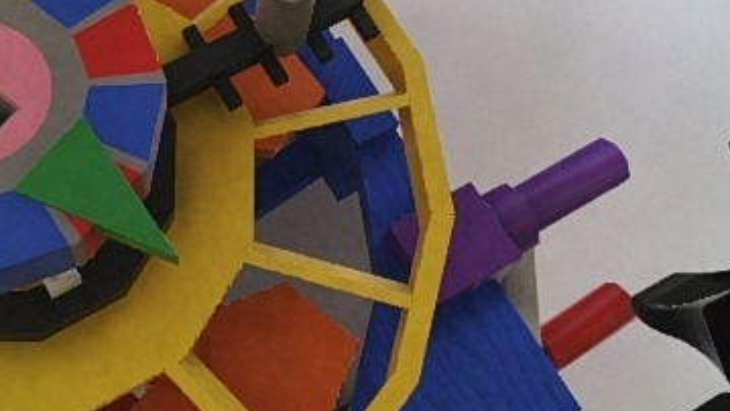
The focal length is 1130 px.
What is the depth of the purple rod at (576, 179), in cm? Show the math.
True size ≈ 3.6 cm
Edge pixels: (530, 207), (624, 152)
Apparent size = sqrt((624 - 530)^2 + (207 - 152)^2) = 109 px
Depth = focal length * true size / apparent size = 1130 * 3.6 / 109 = 37.3 cm
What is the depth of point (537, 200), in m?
0.356
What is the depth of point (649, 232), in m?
0.529
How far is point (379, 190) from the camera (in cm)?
35.9
